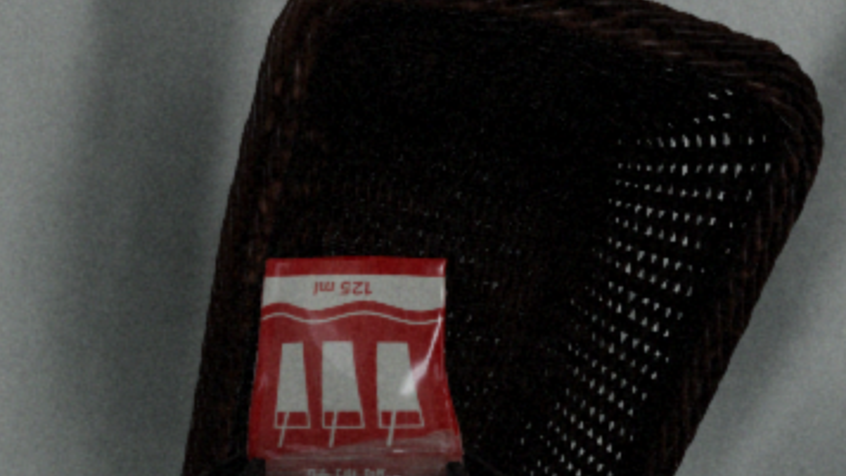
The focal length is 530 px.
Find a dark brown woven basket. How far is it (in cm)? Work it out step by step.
Position in the image: (536, 50)
Edges: (227, 204), (760, 292)
Span in the image = sqrt((760 - 227)**2 + (292 - 204)**2) = 540 px
Actual span ~ 19.1 cm
Distance from the camera = focal length * actual span / span in the image = 530 * 19.1 / 540 = 18.7 cm
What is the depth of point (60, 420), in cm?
29.7
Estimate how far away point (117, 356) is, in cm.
28.9
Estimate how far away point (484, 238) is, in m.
0.277
